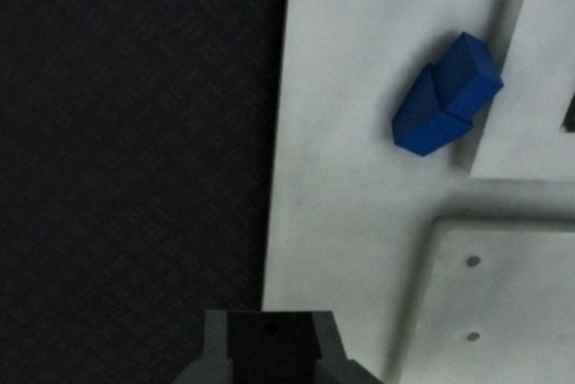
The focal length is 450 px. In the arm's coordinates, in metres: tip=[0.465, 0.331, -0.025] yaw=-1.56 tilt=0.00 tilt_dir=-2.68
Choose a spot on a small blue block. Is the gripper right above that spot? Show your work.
Small blue block: pixel (423, 132)
Going straight down, the gripper lands at: (257, 239)
Gap right in the picture ≈ 0.037 m
Gap up in the picture ≈ 0.042 m
Picture right, in the arm's axes = (cos(yaw), sin(yaw)) = (cos(-1.56), sin(-1.56)) = (0.011, -1.000)
Picture up, in the arm's axes = (-sin(yaw), cos(yaw)) = (1.000, 0.011)
Move = gap right × picture right + gap up × picture up = 0.037 × (0.011, -1.000) + 0.042 × (1.000, 0.011) = (0.042, -0.037) m
Target = tip + move = (0.465, 0.331) + (0.042, -0.037) = (0.507, 0.294) m
Length of the move = √(0.042² + (-0.037)²) = 0.056 m
Lined up (within 0.02 m)? 0.056 ≥ 0.02, so no
